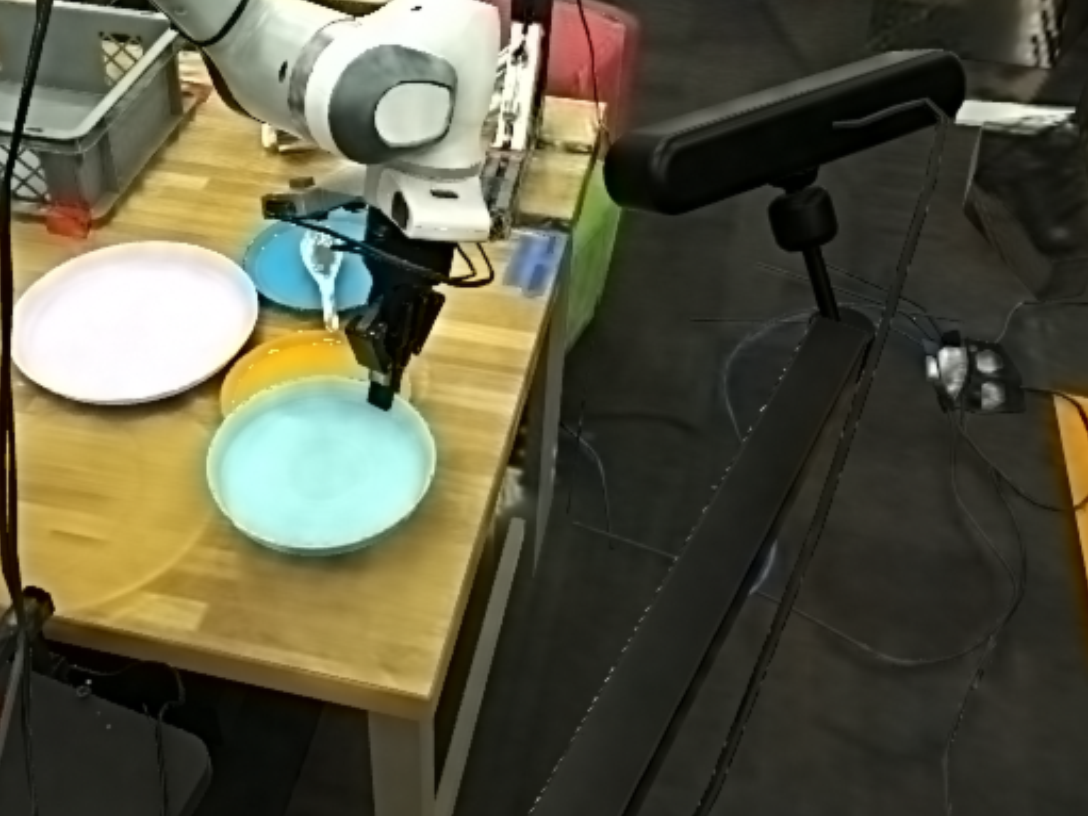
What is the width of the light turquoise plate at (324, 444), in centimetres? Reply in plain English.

Around 18.7 cm, I'd say.

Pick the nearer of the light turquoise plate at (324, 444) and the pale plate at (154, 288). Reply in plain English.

The light turquoise plate.

